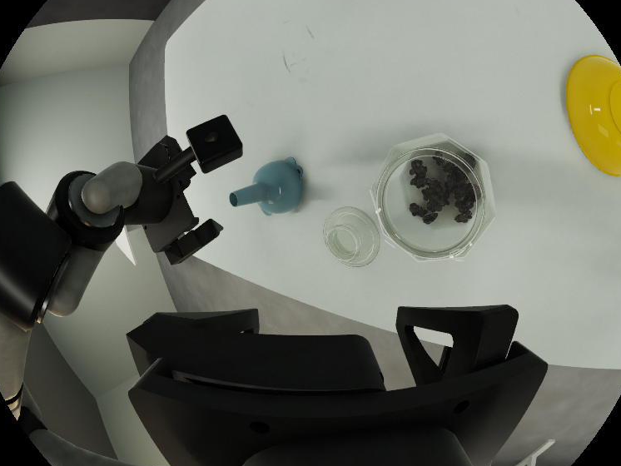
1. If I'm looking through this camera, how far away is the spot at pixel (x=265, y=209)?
~41.8cm
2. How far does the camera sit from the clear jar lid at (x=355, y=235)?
~32.5cm
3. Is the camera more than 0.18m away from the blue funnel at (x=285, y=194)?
yes
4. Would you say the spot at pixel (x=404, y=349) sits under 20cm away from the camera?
yes
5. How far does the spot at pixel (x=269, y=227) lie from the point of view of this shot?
~49.7cm
